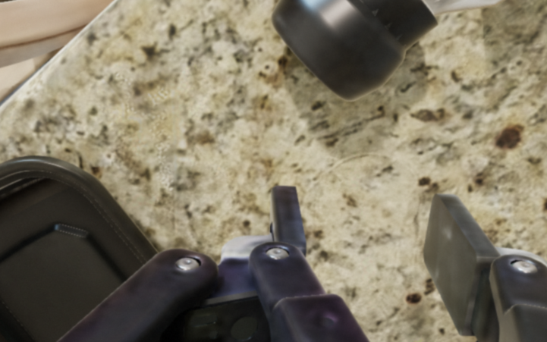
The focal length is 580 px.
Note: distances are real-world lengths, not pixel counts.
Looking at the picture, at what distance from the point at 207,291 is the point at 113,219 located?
0.138 metres

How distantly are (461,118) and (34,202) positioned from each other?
207mm

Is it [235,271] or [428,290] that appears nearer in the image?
[235,271]

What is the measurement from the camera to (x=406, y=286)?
0.971 feet

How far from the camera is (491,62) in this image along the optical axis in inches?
10.02

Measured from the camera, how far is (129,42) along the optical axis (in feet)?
0.840

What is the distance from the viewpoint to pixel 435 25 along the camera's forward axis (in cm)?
21.2

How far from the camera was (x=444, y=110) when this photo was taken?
26.3 cm

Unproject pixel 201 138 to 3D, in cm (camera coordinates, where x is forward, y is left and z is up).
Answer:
(27.1, 3.4, 1.5)

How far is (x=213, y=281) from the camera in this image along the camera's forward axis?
11.5cm

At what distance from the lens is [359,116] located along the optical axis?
0.265 metres

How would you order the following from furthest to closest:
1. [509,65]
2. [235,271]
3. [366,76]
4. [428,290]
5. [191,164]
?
[428,290], [191,164], [509,65], [366,76], [235,271]

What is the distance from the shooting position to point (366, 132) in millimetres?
268

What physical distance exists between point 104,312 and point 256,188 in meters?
0.182

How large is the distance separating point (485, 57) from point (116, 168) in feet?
0.574

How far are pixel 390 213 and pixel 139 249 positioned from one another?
0.119 m

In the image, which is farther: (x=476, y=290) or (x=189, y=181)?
(x=189, y=181)

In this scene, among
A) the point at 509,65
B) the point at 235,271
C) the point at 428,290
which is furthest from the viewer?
the point at 428,290

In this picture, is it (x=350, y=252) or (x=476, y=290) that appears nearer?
(x=476, y=290)

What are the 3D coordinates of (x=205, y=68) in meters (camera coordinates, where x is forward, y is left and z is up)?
(0.259, 0.030, 0.046)

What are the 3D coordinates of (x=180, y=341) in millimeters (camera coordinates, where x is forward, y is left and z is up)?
(117, 19, -34)

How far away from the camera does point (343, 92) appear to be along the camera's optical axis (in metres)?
0.214

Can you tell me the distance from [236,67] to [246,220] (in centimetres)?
7.6
